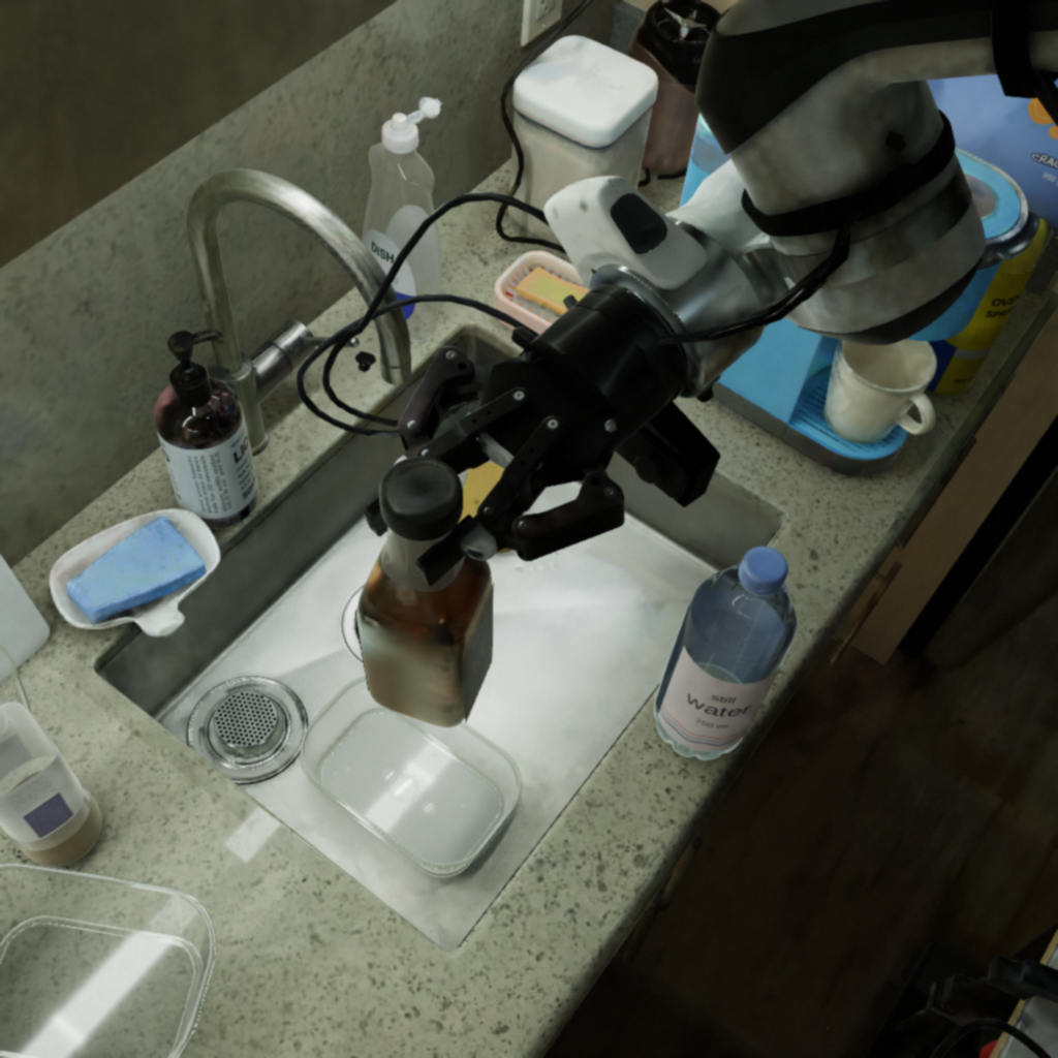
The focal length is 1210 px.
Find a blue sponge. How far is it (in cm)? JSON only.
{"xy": [145, 559], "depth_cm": 104.6}
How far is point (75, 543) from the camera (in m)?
1.090
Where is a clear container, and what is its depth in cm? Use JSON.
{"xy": [437, 786], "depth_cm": 114.7}
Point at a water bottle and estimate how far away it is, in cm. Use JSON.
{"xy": [742, 629], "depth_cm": 84.7}
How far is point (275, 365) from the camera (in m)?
1.122
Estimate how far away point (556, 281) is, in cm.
126.4
